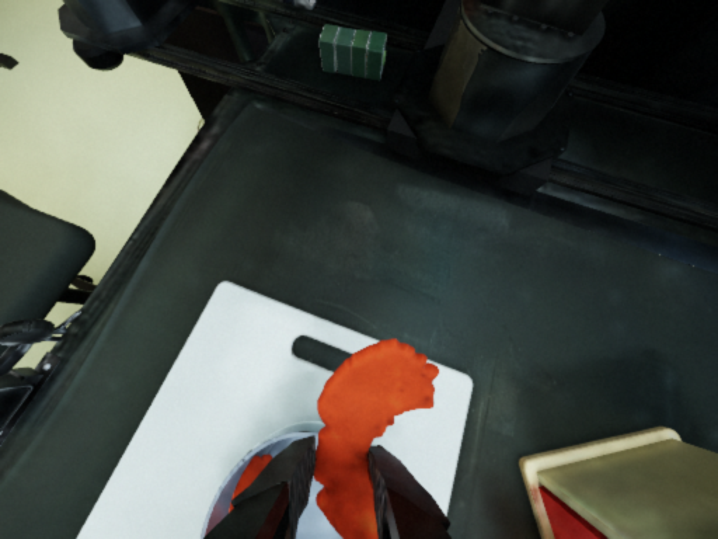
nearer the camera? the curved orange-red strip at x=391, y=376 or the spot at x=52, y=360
the curved orange-red strip at x=391, y=376
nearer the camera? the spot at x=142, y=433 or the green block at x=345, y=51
the spot at x=142, y=433
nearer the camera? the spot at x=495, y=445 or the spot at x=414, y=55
the spot at x=495, y=445
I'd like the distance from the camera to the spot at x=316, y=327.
221 mm
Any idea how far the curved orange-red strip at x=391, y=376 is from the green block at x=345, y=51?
406 mm
